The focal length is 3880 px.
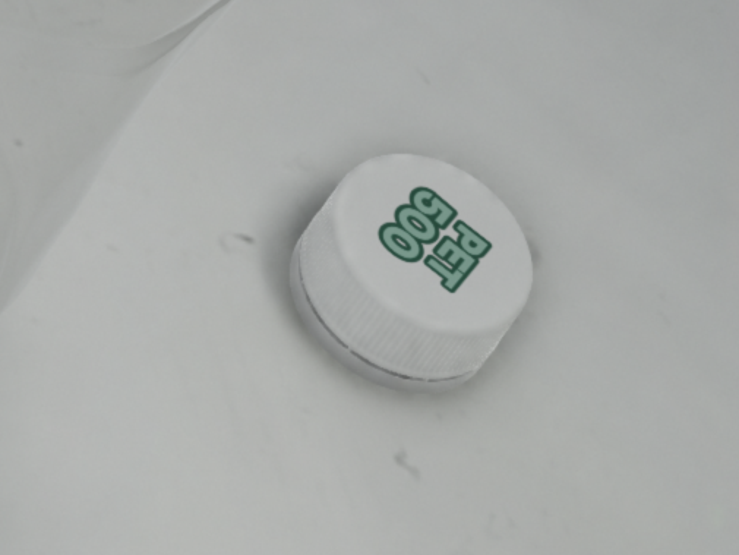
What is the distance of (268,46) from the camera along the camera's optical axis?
547 millimetres

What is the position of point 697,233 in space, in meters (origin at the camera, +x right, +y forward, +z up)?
(0.047, 0.561, 0.006)

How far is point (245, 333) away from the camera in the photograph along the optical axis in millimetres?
514

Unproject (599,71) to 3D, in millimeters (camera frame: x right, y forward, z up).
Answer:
(34, 572, 30)

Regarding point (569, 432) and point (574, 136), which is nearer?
point (569, 432)

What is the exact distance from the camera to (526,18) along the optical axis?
572mm

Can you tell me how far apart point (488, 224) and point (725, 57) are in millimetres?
77

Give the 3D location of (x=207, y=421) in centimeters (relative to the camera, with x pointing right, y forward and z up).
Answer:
(-2.1, 50.2, -1.9)

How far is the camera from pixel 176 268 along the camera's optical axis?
515mm

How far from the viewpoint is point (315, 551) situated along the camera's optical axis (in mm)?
497

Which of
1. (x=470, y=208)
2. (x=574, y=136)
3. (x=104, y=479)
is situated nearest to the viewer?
(x=104, y=479)

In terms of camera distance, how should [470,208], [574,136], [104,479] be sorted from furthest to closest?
[574,136], [470,208], [104,479]

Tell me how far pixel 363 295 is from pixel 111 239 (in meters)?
0.03

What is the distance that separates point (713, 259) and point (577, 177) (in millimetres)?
23

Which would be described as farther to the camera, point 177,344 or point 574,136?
point 574,136

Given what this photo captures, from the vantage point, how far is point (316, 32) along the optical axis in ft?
1.81

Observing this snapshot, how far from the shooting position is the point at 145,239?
0.52 metres

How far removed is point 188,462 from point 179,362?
0.02 m

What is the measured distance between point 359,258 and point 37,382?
4.7 cm

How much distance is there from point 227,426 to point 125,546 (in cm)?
2.6

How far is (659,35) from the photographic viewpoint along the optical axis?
582 millimetres

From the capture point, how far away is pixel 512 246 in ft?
1.72
